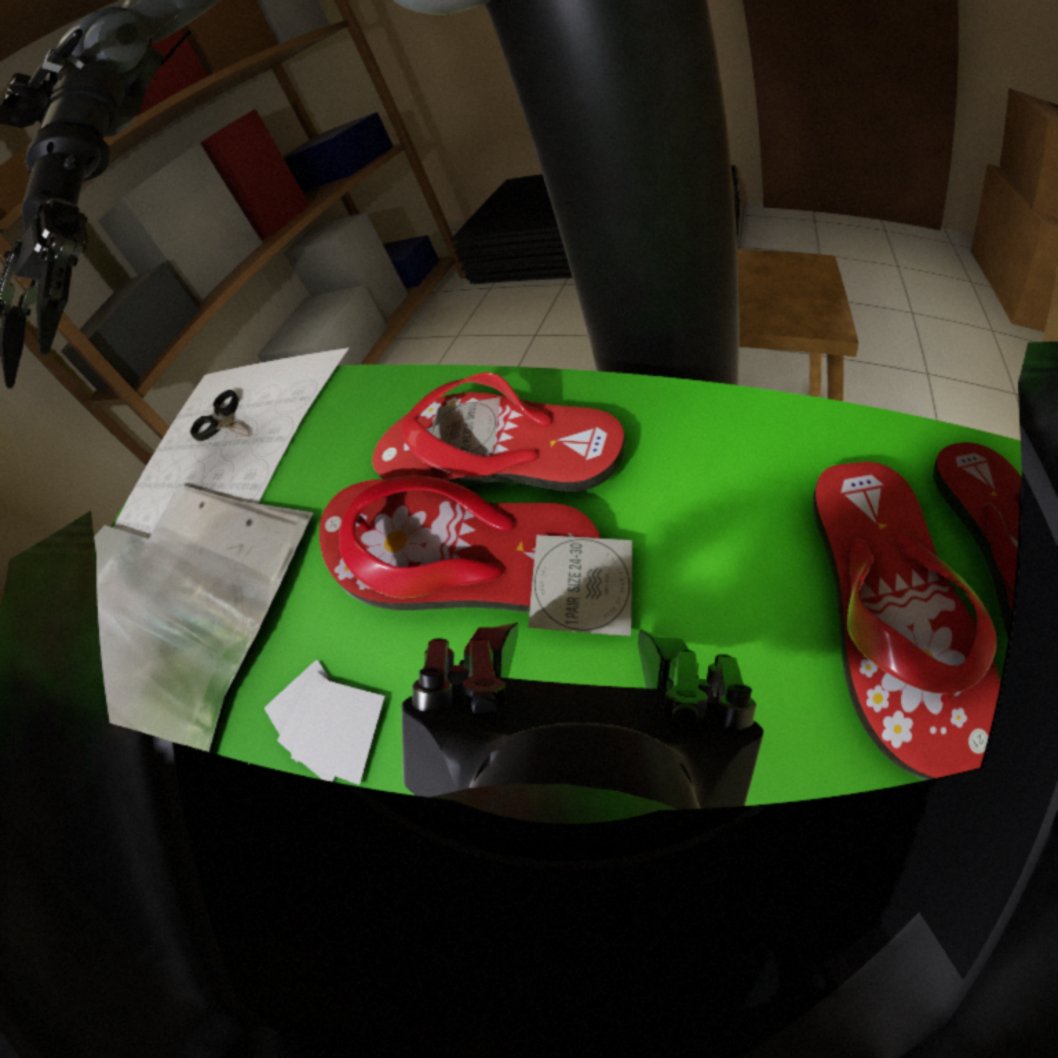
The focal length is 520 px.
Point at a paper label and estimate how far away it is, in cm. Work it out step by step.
Position in the image: (586, 598)
Edges: (533, 580), (630, 588)
Span in pixels = sqrt((630 - 533)^2 + (588 - 580)^2) = 97 px
Real span: about 4.8 cm
Distance = focal length * real span / span in pixels = 520 * 4.8 / 97 = 25.7 cm
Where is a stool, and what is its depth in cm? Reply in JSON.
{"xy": [792, 321], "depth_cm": 75.9}
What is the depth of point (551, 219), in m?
1.62
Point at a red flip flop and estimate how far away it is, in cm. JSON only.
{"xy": [901, 623], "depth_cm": 19.3}
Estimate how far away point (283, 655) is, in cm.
29.5
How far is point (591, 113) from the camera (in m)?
0.22
